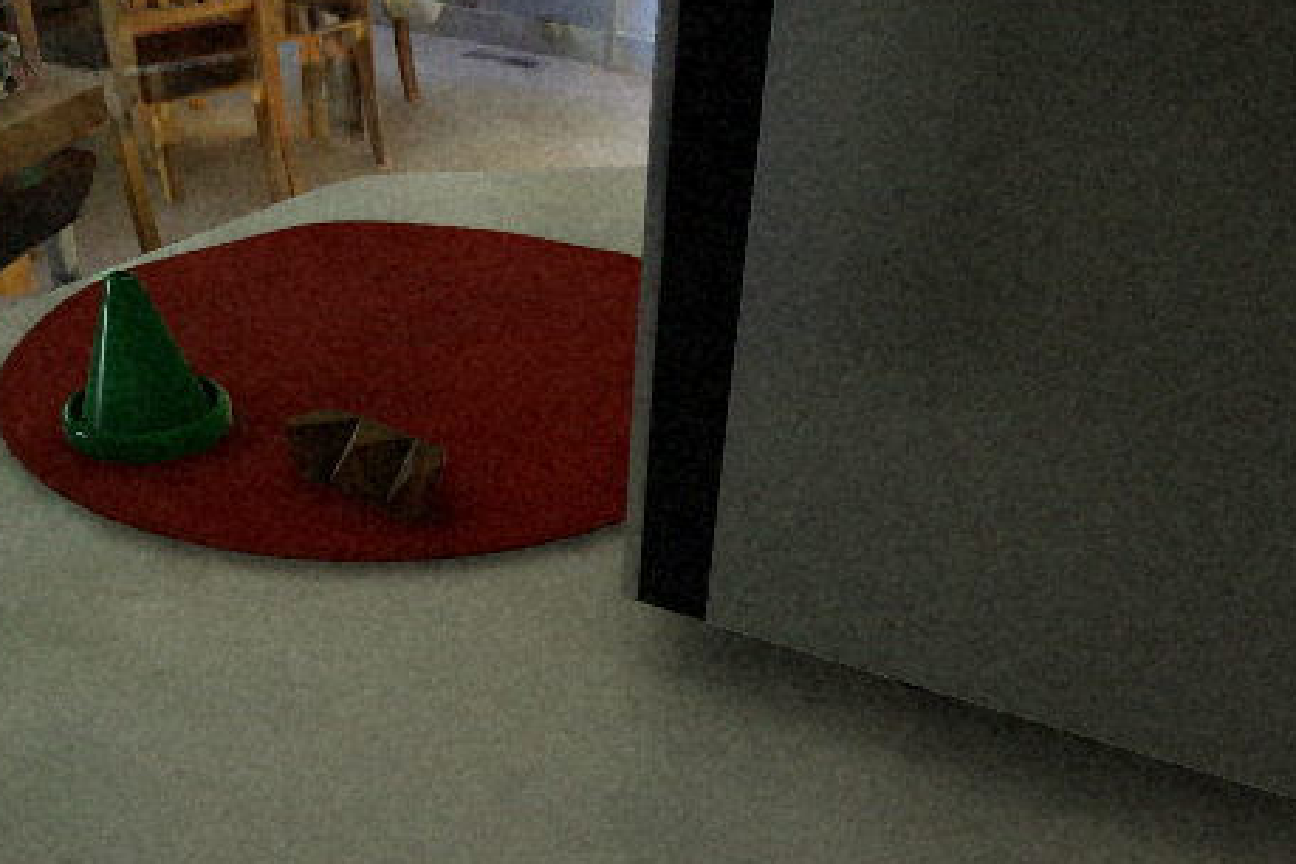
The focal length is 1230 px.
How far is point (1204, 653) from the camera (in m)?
0.339
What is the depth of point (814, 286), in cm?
32.8
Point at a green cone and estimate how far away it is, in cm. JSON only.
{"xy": [128, 424], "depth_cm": 51.9}
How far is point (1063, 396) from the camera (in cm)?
31.7
